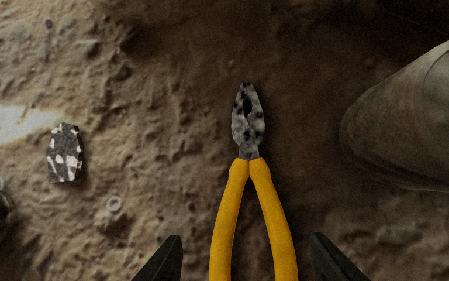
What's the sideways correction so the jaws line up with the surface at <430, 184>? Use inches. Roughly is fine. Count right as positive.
+3
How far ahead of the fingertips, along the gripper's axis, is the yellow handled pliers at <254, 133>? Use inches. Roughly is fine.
3
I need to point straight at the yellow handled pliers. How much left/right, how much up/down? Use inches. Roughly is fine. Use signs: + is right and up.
[+0, +1]
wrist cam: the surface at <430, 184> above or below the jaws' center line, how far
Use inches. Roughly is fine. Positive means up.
+1
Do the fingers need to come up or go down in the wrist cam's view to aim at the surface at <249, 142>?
up
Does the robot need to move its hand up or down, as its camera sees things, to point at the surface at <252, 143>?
up
